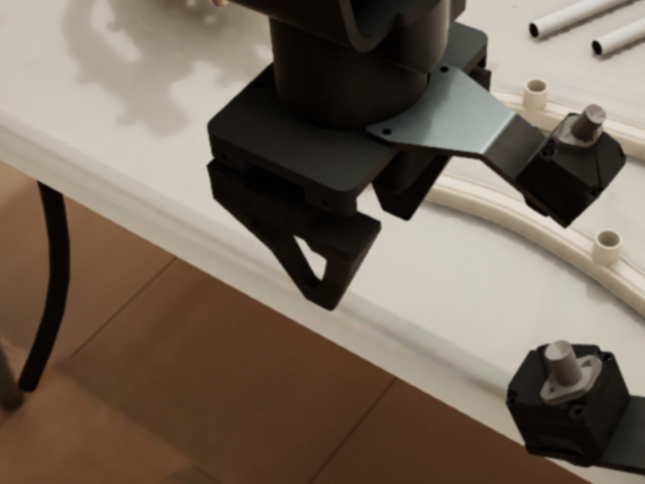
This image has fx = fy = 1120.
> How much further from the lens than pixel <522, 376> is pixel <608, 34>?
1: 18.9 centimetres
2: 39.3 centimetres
2
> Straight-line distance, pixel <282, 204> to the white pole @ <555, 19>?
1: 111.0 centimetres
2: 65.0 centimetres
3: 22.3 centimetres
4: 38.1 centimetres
4
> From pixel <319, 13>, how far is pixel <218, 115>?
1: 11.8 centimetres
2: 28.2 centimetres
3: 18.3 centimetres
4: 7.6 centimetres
4
